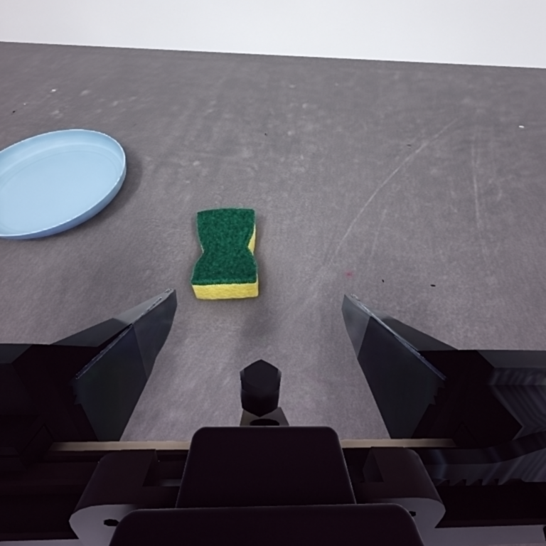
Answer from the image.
Operator: camera to point [63, 478] longer than camera to the blue plate @ [72, 170]?
(a) Yes (b) No
Robot: b
Operator: I want to know how far point [119, 207] is from the camera.
(a) 33 cm (b) 56 cm (c) 93 cm
Robot: a
Operator: The blue plate @ [72, 170] from point [292, 221], distance?
(a) 4 cm (b) 8 cm (c) 33 cm (d) 16 cm
Robot: c
